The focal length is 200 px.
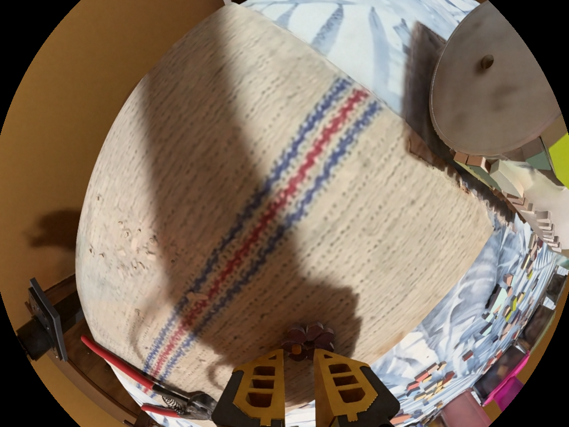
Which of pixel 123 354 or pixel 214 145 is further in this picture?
pixel 123 354

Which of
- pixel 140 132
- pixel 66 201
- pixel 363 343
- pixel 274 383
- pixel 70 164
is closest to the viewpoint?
pixel 274 383

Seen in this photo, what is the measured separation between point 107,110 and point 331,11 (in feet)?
2.587

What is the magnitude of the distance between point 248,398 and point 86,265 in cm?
17.1

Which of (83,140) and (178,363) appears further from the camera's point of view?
(83,140)

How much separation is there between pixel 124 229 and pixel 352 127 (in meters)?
0.153

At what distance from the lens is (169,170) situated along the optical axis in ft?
0.329

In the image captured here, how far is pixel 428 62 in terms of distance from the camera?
88 millimetres

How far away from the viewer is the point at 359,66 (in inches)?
3.61

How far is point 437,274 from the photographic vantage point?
4.39 inches

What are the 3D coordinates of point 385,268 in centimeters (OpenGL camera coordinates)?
(6.2, -3.4, -11.0)

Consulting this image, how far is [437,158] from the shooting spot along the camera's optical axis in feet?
0.321

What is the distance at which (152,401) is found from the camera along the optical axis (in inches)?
6.18

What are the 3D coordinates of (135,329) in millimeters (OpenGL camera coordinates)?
(-129, -101, -123)

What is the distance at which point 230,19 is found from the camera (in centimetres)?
8.4

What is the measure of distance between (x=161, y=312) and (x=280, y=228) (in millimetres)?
110

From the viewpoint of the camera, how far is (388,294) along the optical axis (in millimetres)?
113

